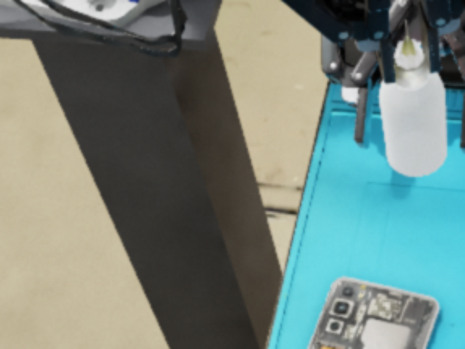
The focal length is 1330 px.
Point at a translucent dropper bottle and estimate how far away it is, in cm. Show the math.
Pixel: (402, 125)
Endpoints: (384, 130), (445, 122)
Size in pixels = sqrt((445 - 384)^2 + (130 - 122)^2) = 62 px
True size: about 3.5 cm
Distance = focal length * true size / size in pixels = 1330 * 3.5 / 62 = 75.1 cm
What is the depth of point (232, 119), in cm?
131.7
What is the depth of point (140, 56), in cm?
110.3
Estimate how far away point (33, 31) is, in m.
1.032
